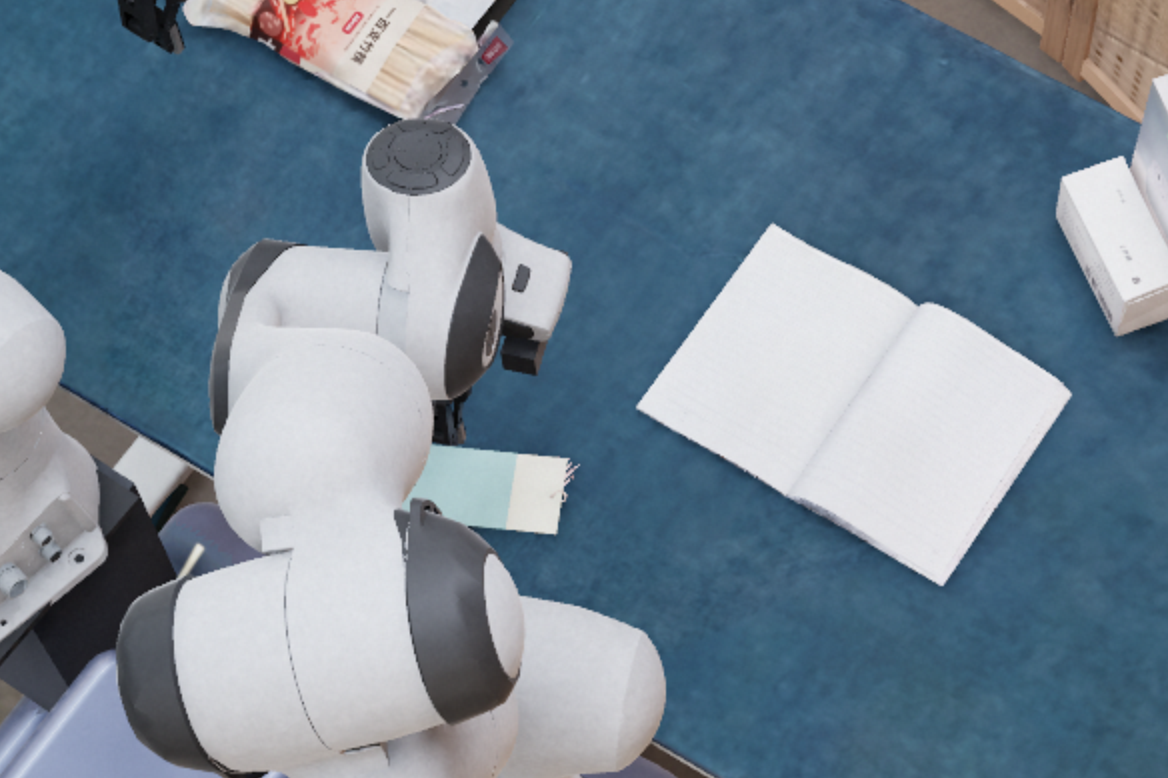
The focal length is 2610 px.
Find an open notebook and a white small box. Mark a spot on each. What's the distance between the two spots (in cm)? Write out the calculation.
Open notebook: pixel (759, 385), depth ≈ 218.4 cm
White small box: pixel (1105, 209), depth ≈ 219.3 cm
Difference in the image plane ≈ 32.6 cm
Depth difference = 219.3 − 218.4 = 0.9 cm
Straight-line distance = √(difference in the image plane² + depth difference²) = √(32.6² + 0.9²) = 32.6 cm
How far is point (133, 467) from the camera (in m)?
2.932
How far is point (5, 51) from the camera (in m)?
2.331
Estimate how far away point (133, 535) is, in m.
2.200
